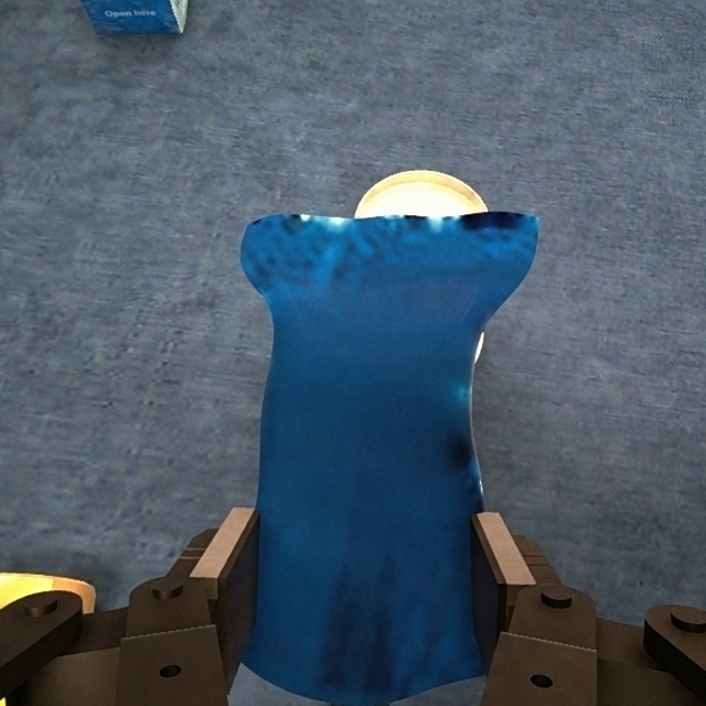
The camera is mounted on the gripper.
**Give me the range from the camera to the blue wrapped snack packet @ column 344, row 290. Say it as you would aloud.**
Six inches.

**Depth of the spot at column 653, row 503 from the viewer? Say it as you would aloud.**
Eleven inches.

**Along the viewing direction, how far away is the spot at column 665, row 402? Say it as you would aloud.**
Twelve inches.

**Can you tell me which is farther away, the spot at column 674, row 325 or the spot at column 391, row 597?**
The spot at column 674, row 325.

